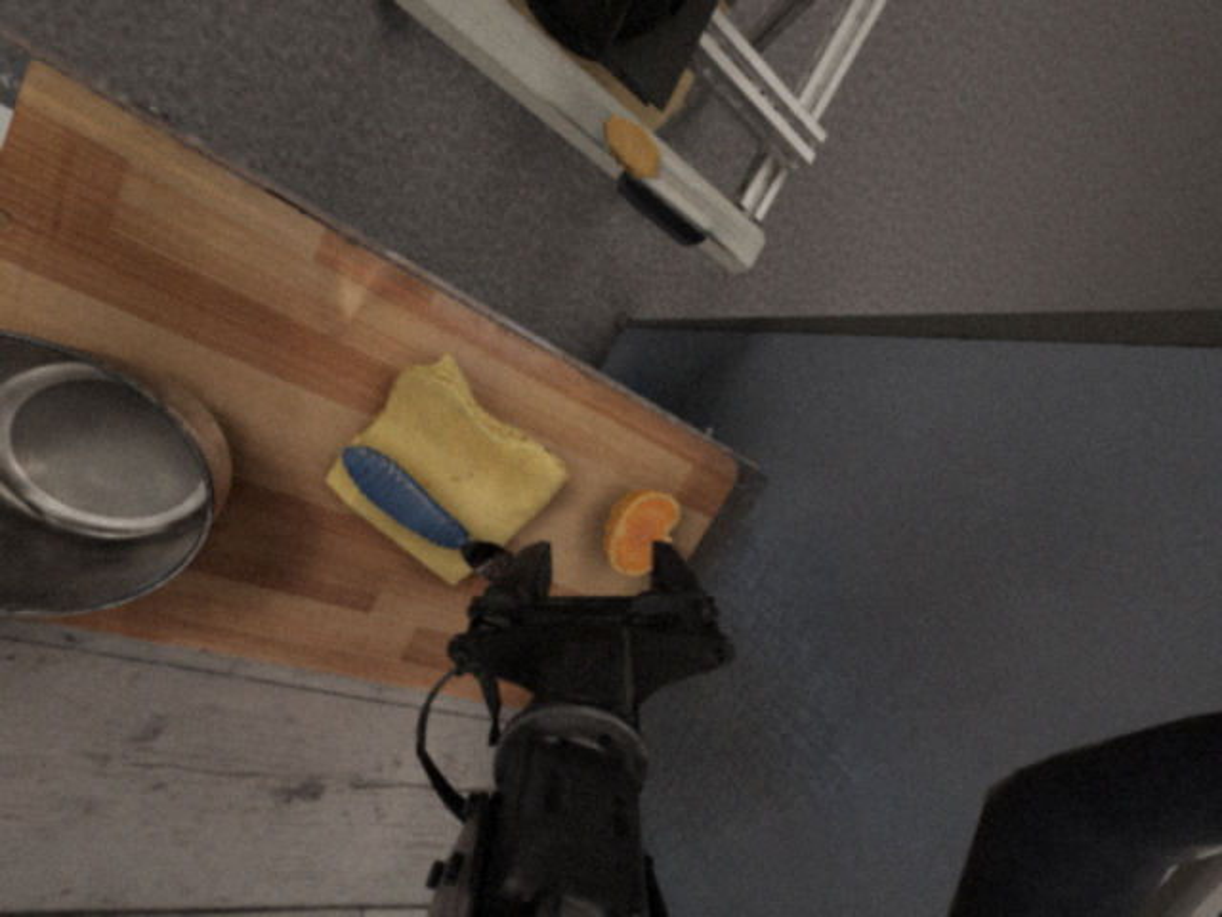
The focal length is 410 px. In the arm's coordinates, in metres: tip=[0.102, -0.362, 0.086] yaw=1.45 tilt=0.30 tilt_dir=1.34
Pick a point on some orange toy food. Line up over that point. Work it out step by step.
Orange toy food: at (650, 520)
Where the gripper would land: (570, 499)
Error right in the picture ≈ 0.045 m
Error up in the picture ≈ -0.008 m
Picture right, in the arm's axes = (cos(yaw), sin(yaw)) = (cos(1.45), sin(1.45)) = (0.121, 0.993)
Picture up, in the arm's axes = (-sin(yaw), cos(yaw)) = (-0.993, 0.121)
Move = error right × picture right + error up × picture up = 0.045 × (0.121, 0.993) + (-0.008) × (-0.993, 0.121) = (0.013, 0.044) m
New position = tip + move = (0.102, -0.362) + (0.013, 0.044) = (0.115, -0.318) m
Length of the move = √(0.013² + 0.044²) = 0.046 m
Already lined up (within 0.02 m)? 0.046 ≥ 0.02, so no
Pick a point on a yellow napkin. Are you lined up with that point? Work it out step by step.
Yellow napkin: at (480, 453)
Where the gripper would land: (570, 499)
Error right in the picture ≈ -0.055 m
Error up in the picture ≈ 0.046 m
Picture right, in the arm's axes = (cos(yaw), sin(yaw)) = (cos(1.45), sin(1.45)) = (0.121, 0.993)
Picture up, in the arm's axes = (-sin(yaw), cos(yaw)) = (-0.993, 0.121)
Move = error right × picture right + error up × picture up = -0.055 × (0.121, 0.993) + 0.046 × (-0.993, 0.121) = (-0.052, -0.049) m
New position = tip + move = (0.102, -0.362) + (-0.052, -0.049) = (0.050, -0.411) m
Length of the move = √((-0.052)² + (-0.049)²) = 0.071 m
Lined up (within 0.02 m)? 0.071 ≥ 0.02, so no
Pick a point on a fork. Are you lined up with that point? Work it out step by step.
Fork: at (398, 484)
Where the gripper would land: (570, 499)
Error right in the picture ≈ -0.099 m
Error up in the picture ≈ 0.033 m
Picture right, in the arm's axes = (cos(yaw), sin(yaw)) = (cos(1.45), sin(1.45)) = (0.121, 0.993)
Picture up, in the arm's axes = (-sin(yaw), cos(yaw)) = (-0.993, 0.121)
Move = error right × picture right + error up × picture up = -0.099 × (0.121, 0.993) + 0.033 × (-0.993, 0.121) = (-0.045, -0.094) m
New position = tip + move = (0.102, -0.362) + (-0.045, -0.094) = (0.057, -0.456) m
Length of the move = √((-0.045)² + (-0.094)²) = 0.104 m
Lined up (within 0.02 m)? 0.104 ≥ 0.02, so no
